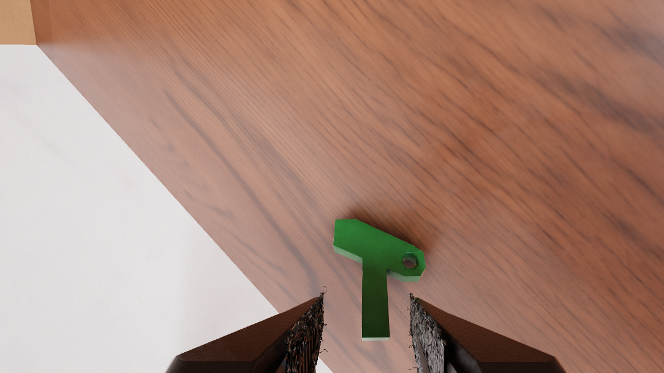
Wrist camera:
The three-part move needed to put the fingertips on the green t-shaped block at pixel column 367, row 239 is 0 centimeters left, 2 centimeters up and 4 centimeters forward.
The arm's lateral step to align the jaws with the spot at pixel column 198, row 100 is 13 centimeters left.
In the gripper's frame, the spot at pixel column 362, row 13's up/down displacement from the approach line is 15 centimeters up.
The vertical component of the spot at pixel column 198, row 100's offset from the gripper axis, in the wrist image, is 12 centimeters up.
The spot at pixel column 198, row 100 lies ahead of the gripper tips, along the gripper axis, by 8 centimeters.
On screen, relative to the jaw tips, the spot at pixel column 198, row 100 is higher.
